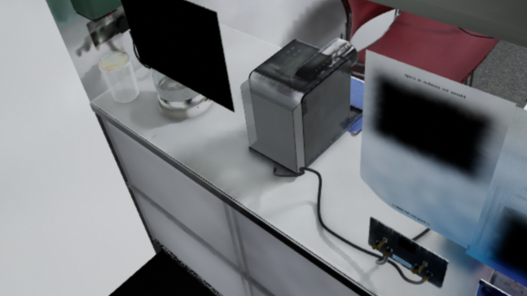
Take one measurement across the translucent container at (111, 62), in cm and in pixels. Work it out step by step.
Real span ~ 10.6 cm
Edges: (98, 67), (131, 56)
Apparent span = sqrt((131 - 98)**2 + (67 - 56)**2) = 35 px
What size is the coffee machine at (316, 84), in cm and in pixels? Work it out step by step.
Real span ~ 37.7 cm
Edges: (248, 148), (355, 49)
Apparent span = sqrt((355 - 248)**2 + (148 - 49)**2) = 146 px
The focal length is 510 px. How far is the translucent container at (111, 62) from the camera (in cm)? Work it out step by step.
Depth = focal length * real span / apparent span = 510 * 10.6 / 35 = 154.5 cm
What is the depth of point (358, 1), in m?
2.214
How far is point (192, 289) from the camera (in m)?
2.182
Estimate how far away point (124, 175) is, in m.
1.968
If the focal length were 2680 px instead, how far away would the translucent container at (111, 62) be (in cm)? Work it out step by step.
Depth = focal length * real span / apparent span = 2680 * 10.6 / 35 = 811.7 cm
